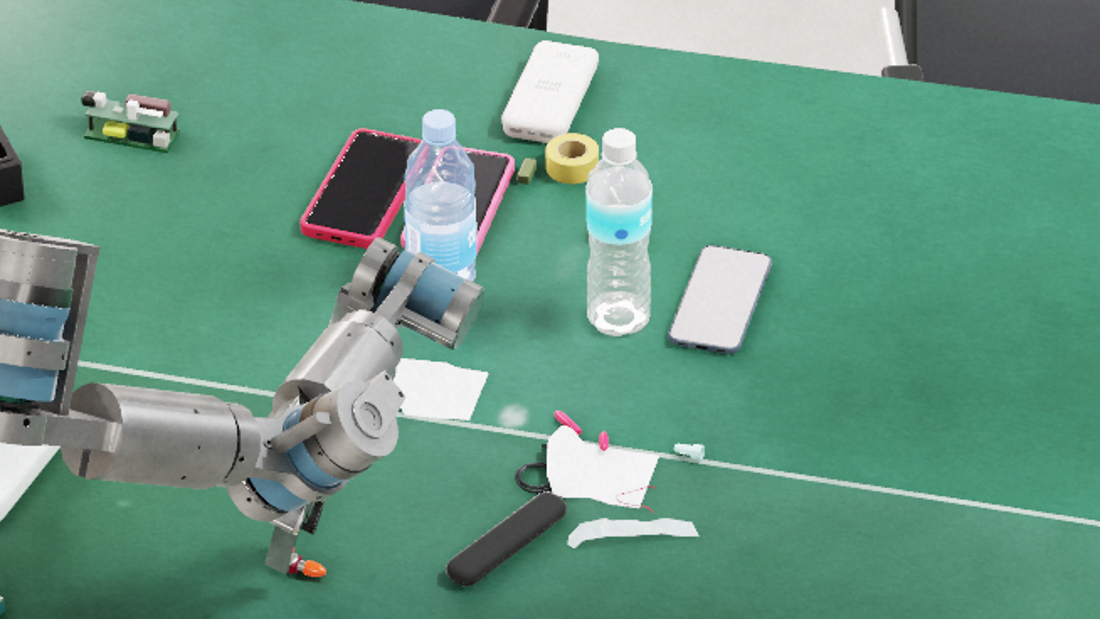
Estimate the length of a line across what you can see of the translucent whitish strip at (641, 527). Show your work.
Actual span ≈ 11.4 cm
Opposite edges: (568, 535), (692, 523)
Span in the image = √((692 - 568)² + (535 - 523)²) = 125 px
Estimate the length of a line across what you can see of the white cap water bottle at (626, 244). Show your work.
Actual span ≈ 5.6 cm
Opposite edges: (588, 244), (647, 244)
Span in the image = 647 - 588 = 59 px
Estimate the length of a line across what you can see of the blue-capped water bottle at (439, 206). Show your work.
Actual span ≈ 6.8 cm
Opposite edges: (405, 206), (475, 206)
Span in the image = 475 - 405 = 70 px
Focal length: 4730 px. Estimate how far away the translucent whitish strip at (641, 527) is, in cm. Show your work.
Distance = focal length × actual span / span in the image = 4730 × 11.4 / 125 = 431.4 cm
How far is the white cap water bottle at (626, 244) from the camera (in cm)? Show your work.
Distance = focal length × actual span / span in the image = 4730 × 5.6 / 59 = 448.9 cm
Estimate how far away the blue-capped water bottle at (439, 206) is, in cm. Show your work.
Distance = focal length × actual span / span in the image = 4730 × 6.8 / 70 = 459.5 cm
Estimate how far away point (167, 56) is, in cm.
492.1
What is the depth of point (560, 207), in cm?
471.1
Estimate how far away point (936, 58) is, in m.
5.166
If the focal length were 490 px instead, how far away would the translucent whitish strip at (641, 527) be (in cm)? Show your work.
Distance = focal length × actual span / span in the image = 490 × 11.4 / 125 = 44.7 cm
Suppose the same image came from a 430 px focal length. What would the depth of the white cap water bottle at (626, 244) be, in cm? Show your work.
Distance = focal length × actual span / span in the image = 430 × 5.6 / 59 = 40.8 cm
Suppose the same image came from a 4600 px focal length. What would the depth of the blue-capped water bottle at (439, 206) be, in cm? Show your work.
Distance = focal length × actual span / span in the image = 4600 × 6.8 / 70 = 446.9 cm
